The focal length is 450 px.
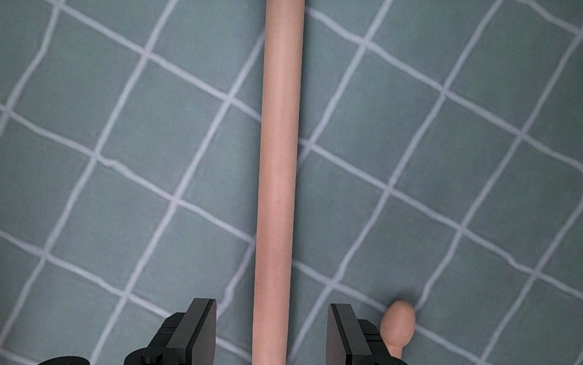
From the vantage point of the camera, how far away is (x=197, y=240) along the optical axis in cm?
19.9

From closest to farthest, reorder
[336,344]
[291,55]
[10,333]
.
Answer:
[336,344] < [291,55] < [10,333]

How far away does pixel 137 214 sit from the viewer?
0.643 ft

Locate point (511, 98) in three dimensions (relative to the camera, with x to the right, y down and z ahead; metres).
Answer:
(0.094, -0.036, 0.194)

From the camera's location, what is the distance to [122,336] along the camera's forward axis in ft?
0.665

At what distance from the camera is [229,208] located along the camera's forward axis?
0.197 m

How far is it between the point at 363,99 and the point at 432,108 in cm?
3.0

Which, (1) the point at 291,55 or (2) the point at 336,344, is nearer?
(2) the point at 336,344

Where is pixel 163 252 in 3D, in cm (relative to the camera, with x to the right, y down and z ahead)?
(-5.6, 3.1, 19.9)

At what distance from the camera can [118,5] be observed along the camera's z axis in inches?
7.33

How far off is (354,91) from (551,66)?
0.084 m

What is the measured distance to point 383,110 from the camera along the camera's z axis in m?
0.194

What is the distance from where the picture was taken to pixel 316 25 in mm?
189

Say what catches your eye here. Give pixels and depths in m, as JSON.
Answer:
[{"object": "wooden drumstick", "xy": [279, 172], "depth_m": 0.180}]

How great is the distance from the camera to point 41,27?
186 mm

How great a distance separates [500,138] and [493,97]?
0.018m

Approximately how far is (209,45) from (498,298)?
0.168 metres
